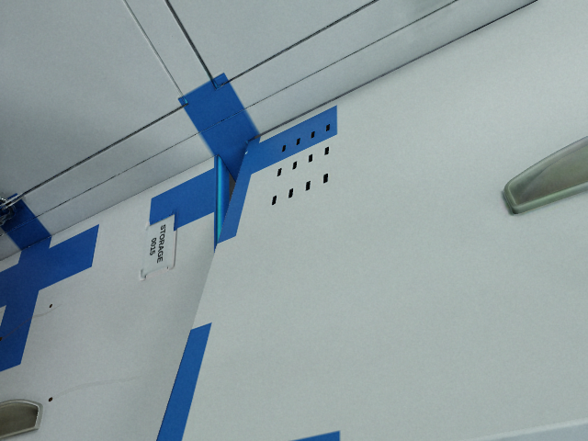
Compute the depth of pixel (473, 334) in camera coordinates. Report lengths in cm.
It's 16.5 cm away.
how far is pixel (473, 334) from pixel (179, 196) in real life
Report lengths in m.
About 0.317 m.
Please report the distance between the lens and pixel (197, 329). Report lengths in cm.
25.2 cm from the camera.
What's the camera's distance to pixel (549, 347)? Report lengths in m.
0.148 m or so.
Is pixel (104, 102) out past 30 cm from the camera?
Yep.
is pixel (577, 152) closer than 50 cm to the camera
Yep.
